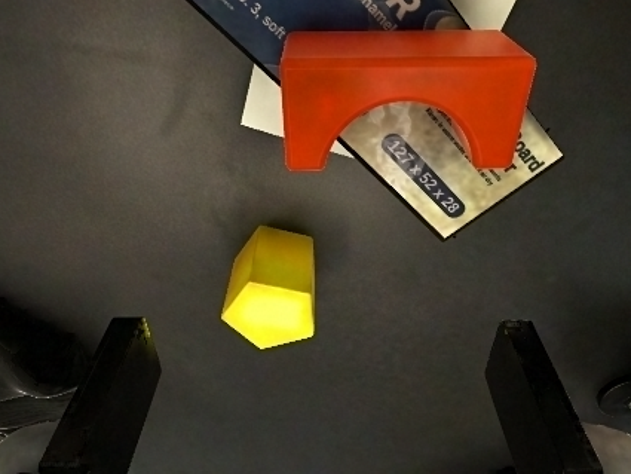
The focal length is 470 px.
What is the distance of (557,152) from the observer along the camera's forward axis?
0.503 ft

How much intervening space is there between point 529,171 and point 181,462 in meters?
0.319

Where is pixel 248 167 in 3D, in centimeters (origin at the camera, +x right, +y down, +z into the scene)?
(-2.9, -3.0, 20.5)

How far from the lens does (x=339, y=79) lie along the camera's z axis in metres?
0.112

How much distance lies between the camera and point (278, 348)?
27.4 centimetres

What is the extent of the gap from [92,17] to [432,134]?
0.416ft

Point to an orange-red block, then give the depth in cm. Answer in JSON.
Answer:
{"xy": [328, 75], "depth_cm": 11.1}

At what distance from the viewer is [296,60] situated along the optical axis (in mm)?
110

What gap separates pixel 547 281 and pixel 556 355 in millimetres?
63

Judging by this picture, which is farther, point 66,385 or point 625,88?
point 66,385

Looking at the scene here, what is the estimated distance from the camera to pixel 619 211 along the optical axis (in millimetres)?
216

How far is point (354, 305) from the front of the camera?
0.831 feet

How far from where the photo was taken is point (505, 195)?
0.536 ft

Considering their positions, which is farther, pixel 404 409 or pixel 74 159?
pixel 404 409

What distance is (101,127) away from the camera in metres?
0.195

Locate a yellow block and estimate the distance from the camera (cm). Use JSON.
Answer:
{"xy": [260, 289], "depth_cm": 19.2}

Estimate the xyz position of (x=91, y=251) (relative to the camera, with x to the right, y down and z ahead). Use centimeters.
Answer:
(-10.9, 0.7, 23.4)

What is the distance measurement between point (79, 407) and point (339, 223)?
146mm

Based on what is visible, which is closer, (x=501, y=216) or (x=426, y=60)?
(x=426, y=60)
